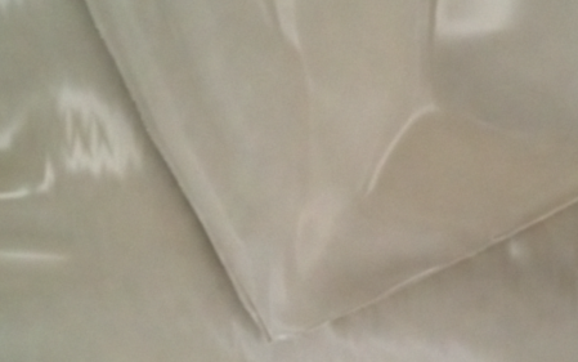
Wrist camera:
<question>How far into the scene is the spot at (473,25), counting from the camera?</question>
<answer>approximately 35.0 centimeters</answer>
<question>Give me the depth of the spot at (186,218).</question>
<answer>approximately 35.8 centimeters</answer>
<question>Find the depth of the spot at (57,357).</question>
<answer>approximately 36.8 centimeters</answer>
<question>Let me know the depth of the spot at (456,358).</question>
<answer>approximately 35.9 centimeters</answer>
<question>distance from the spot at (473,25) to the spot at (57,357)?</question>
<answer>approximately 14.5 centimeters</answer>
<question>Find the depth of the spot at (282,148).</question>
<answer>approximately 33.7 centimeters</answer>
